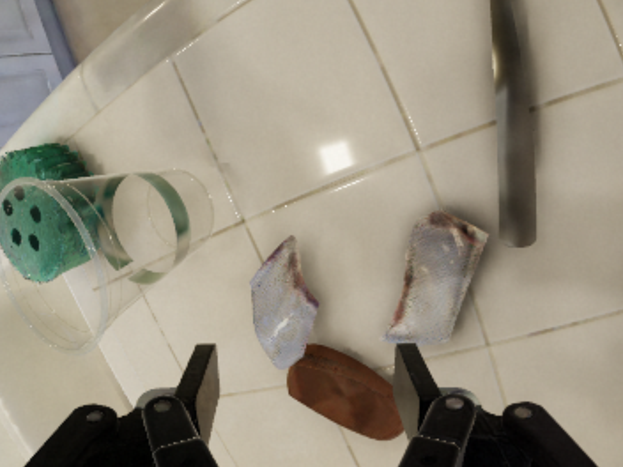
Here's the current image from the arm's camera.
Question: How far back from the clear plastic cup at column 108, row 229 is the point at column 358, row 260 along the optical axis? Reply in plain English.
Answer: My estimate is 63 millimeters.

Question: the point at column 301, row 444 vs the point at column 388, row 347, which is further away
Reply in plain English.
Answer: The point at column 301, row 444 is further away.

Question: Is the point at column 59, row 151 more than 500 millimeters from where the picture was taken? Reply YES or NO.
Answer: NO

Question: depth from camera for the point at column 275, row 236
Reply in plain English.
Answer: Roughly 275 millimeters from the viewpoint.

